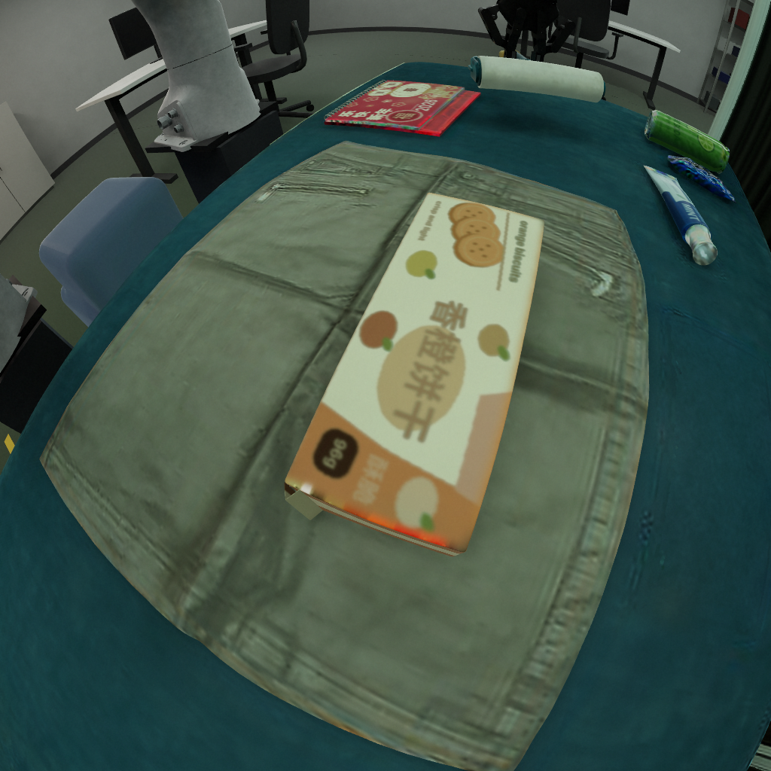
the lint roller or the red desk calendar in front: The lint roller
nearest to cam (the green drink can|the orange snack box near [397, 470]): The orange snack box
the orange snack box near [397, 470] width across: 0.087 metres
